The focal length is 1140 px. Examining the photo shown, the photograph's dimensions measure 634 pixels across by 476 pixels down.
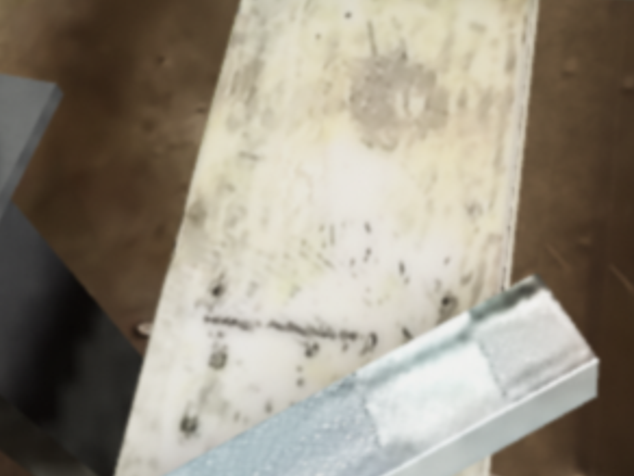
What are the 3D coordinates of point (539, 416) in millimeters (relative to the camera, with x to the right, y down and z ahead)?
(107, 86, 552)

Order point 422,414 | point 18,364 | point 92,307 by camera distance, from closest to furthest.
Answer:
point 422,414 < point 18,364 < point 92,307

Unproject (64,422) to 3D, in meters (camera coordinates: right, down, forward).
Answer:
(-0.210, 0.153, 0.952)

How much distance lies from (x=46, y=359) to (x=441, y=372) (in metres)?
0.458

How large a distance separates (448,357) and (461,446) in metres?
0.041

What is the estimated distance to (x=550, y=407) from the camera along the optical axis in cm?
55.0

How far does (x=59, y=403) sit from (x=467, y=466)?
1.550 ft

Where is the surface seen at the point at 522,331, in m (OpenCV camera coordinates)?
(0.097, 0.044, 0.541)

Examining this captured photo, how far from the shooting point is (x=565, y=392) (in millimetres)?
542

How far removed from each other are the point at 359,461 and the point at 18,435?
534mm

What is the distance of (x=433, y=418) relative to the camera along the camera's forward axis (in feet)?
1.736

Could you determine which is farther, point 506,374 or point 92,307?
point 92,307

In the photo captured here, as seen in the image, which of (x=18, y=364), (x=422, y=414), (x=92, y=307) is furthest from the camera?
(x=92, y=307)

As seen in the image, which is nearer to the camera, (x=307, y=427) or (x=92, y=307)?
(x=307, y=427)

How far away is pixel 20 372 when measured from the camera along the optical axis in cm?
87.3

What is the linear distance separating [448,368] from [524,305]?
0.157 feet

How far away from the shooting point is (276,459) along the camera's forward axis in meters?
0.534

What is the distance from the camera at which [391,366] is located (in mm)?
545

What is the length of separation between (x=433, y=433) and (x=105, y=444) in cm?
57.0

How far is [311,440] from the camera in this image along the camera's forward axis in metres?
0.535

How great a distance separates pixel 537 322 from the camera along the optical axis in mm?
541

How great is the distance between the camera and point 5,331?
2.760 feet
